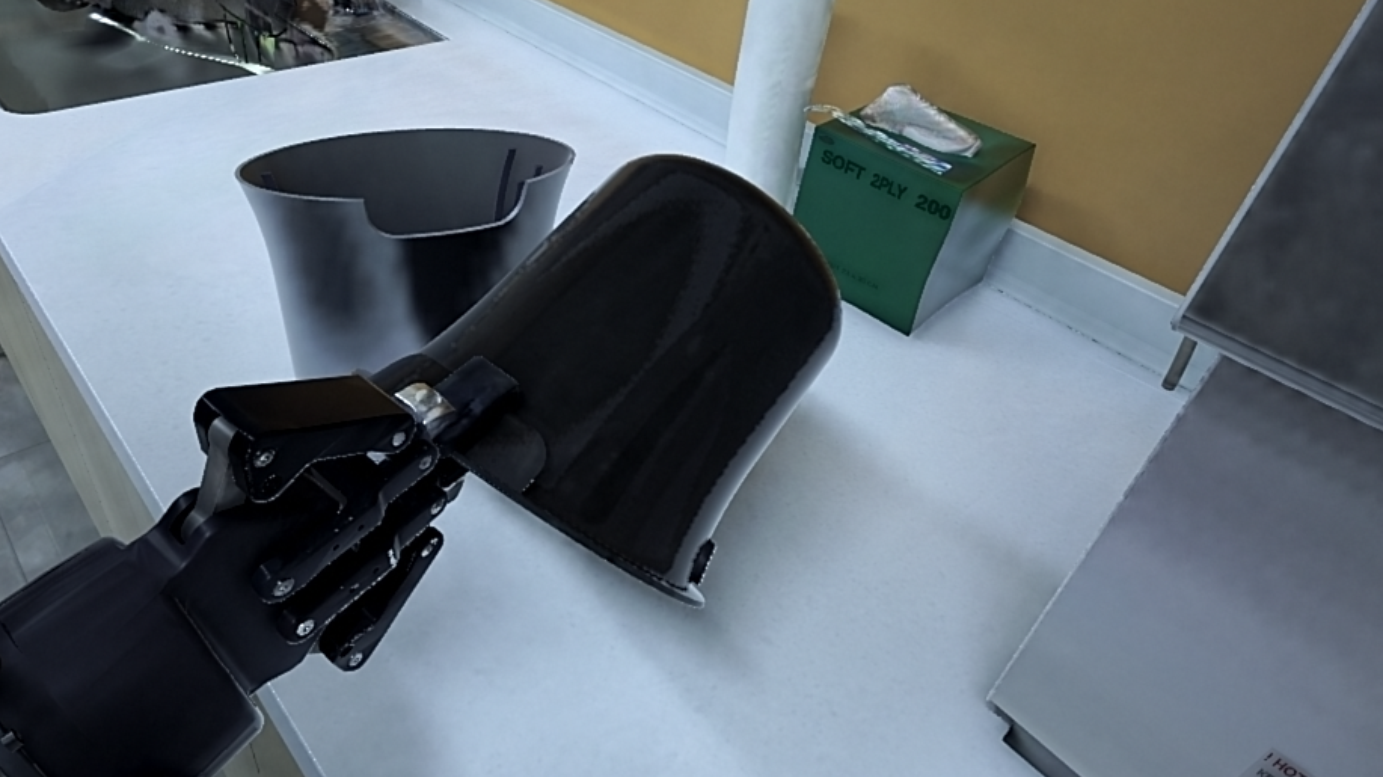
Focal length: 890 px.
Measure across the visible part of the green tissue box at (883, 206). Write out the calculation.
Real span ≈ 15.9 cm
Edge pixels: (802, 176), (995, 248)
Apparent span = √((995 − 802)² + (248 − 176)²) = 206 px
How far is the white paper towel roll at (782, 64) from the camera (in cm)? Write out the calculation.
Real span ≈ 6.1 cm
Edge pixels: (739, 55), (817, 72)
Apparent span = √((817 − 739)² + (72 − 55)²) = 80 px
Depth = focal length × real span / apparent span = 890 × 6.1 / 80 = 67.9 cm
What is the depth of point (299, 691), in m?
0.393
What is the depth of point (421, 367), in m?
0.326
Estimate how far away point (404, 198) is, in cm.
55.5
